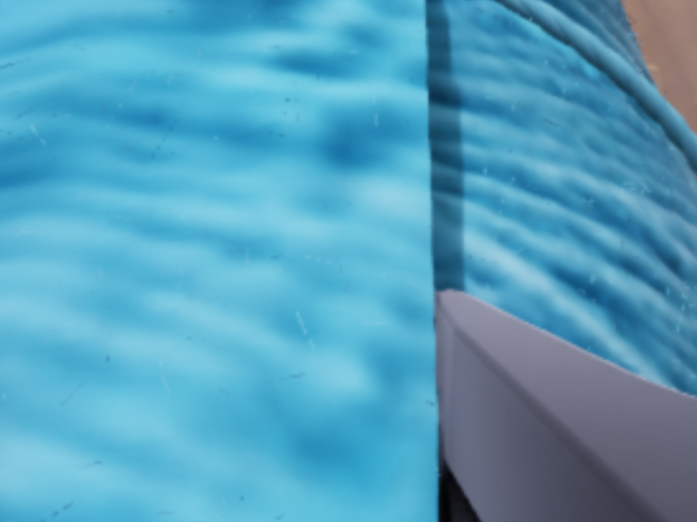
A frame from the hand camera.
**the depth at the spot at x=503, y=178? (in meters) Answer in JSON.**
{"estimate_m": 0.11}

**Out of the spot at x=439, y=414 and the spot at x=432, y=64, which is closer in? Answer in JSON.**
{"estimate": "spot at x=439, y=414"}

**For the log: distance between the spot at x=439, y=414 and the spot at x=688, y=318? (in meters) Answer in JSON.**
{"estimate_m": 0.04}

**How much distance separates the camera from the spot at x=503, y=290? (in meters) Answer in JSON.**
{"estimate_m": 0.10}

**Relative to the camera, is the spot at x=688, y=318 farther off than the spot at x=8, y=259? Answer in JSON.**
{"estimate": true}

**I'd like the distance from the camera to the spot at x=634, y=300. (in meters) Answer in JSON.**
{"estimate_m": 0.11}

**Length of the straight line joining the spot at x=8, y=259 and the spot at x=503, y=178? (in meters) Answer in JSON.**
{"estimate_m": 0.05}

